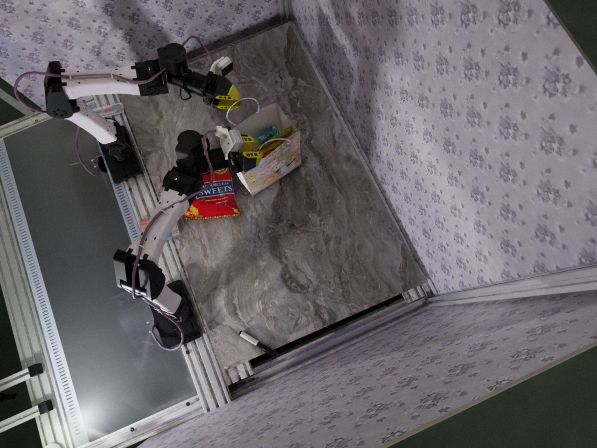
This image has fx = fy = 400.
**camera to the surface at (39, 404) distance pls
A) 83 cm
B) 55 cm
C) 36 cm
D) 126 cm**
D

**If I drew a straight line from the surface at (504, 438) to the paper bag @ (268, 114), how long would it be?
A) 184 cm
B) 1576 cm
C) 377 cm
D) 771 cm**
A

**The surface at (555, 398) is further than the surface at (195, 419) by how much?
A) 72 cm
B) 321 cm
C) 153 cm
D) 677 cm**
A

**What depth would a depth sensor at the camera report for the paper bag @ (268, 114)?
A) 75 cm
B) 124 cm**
B

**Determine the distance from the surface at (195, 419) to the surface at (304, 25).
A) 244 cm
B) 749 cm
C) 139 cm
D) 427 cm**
C

